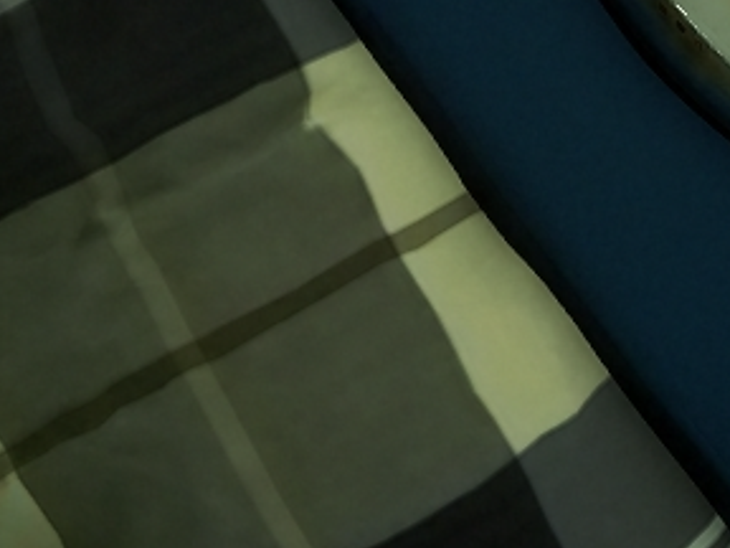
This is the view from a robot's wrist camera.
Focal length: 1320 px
A string stretched from the point at x=115, y=171 to the point at x=178, y=29 would measure 5.1 cm.
Taking depth into account, the point at x=498, y=336 and the point at x=36, y=422 are 15.7 cm apart.
In this image, the depth of the point at x=178, y=29 is roughly 43.1 cm.
Relative to the camera, the point at x=495, y=140 sits at a depth of 43.7 cm.
From the point at x=495, y=140 to the point at x=614, y=526 it is 13.3 cm.
Seen from the camera, the point at x=36, y=422 lies at a depth of 44.6 cm.
